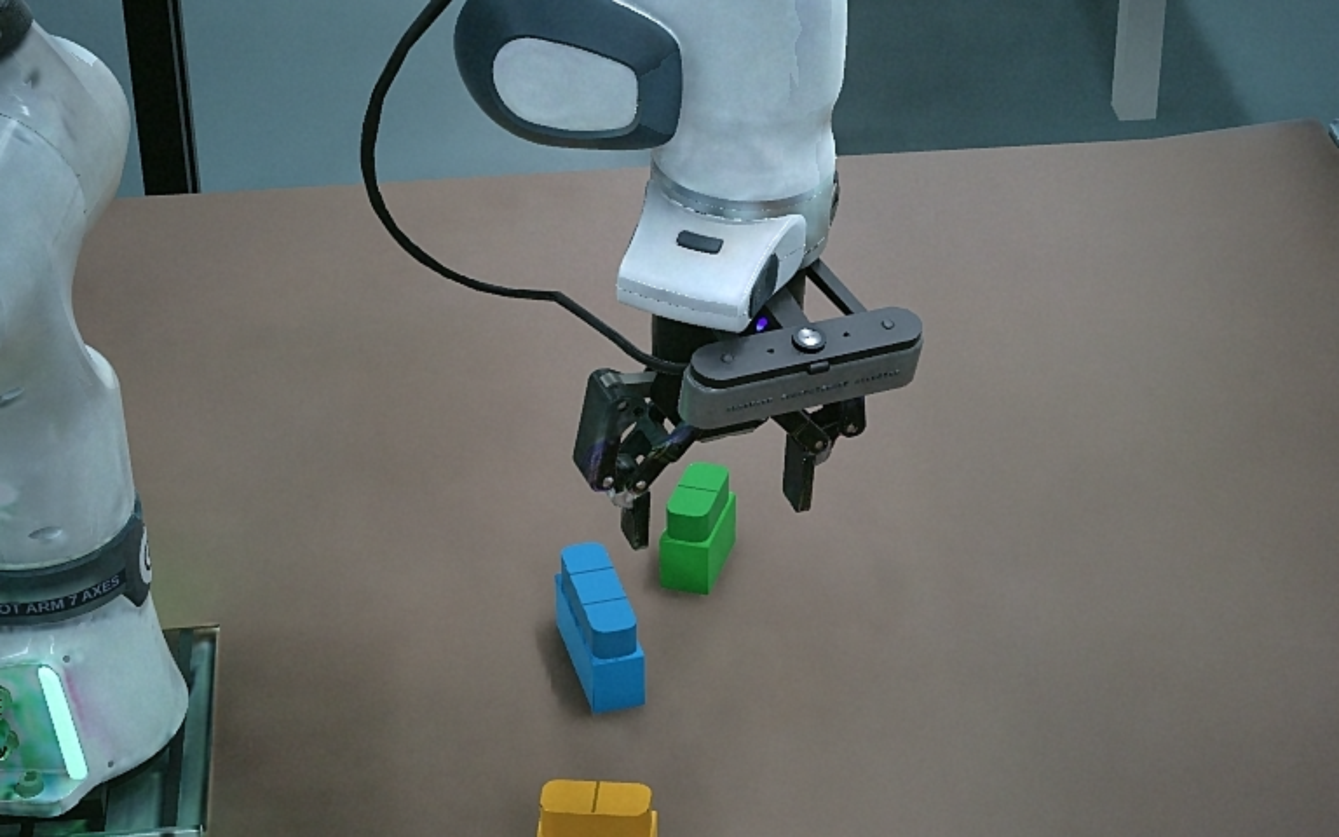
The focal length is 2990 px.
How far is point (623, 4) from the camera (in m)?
1.354
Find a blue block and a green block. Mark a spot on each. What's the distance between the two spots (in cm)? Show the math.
Blue block: pixel (609, 630), depth ≈ 172.5 cm
Green block: pixel (693, 508), depth ≈ 183.0 cm
Offset in the image plane ≈ 8.3 cm
Depth offset = 183.0 - 172.5 = 10.5 cm
Distance = √(offset in the image plane² + depth offset²) = √(8.3² + 10.5²) = 13.4 cm
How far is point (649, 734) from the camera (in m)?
1.735
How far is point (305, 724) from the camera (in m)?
1.747
